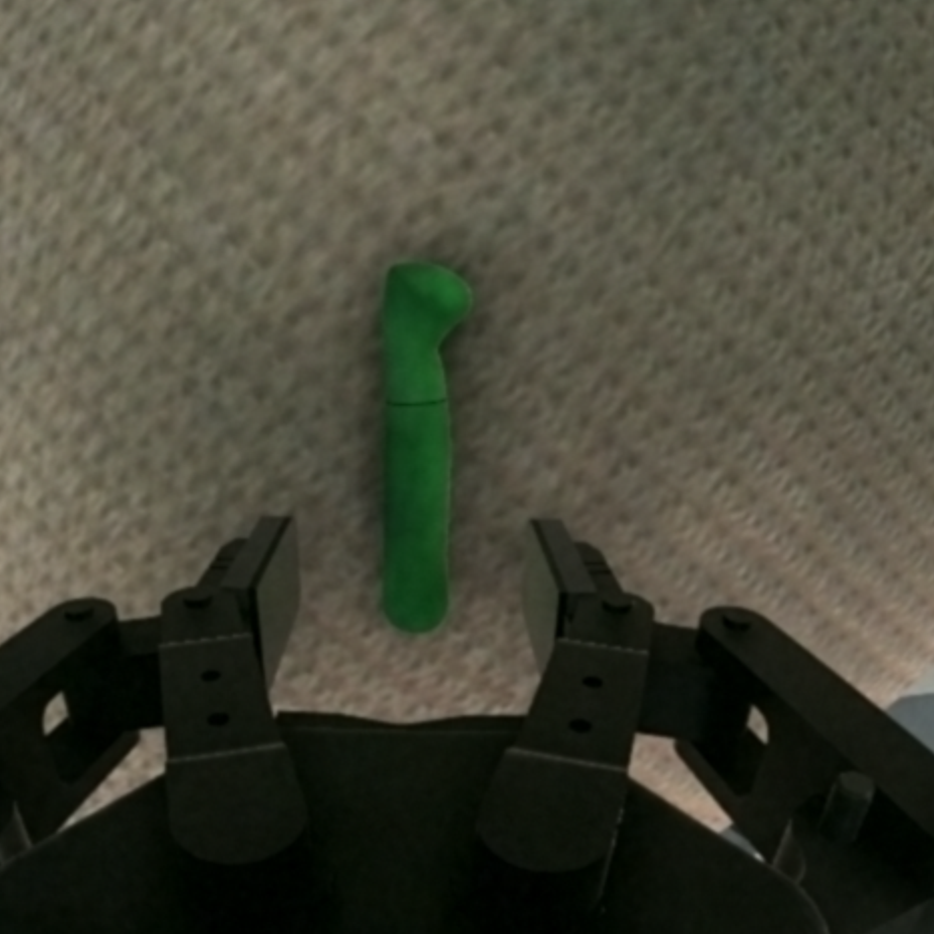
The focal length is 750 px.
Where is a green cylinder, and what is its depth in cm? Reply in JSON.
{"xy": [420, 462], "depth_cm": 15.1}
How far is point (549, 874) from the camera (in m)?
0.053
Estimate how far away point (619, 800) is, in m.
0.061
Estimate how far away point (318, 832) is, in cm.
6.8
